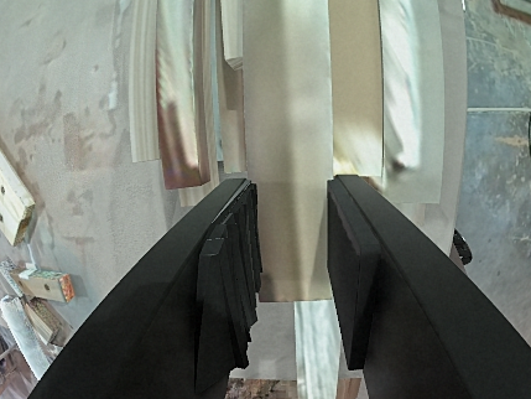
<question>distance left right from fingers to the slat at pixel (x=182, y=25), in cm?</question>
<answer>Looks like 5.4 cm left.</answer>
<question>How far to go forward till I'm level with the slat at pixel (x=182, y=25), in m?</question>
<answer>0.057 m forward.</answer>
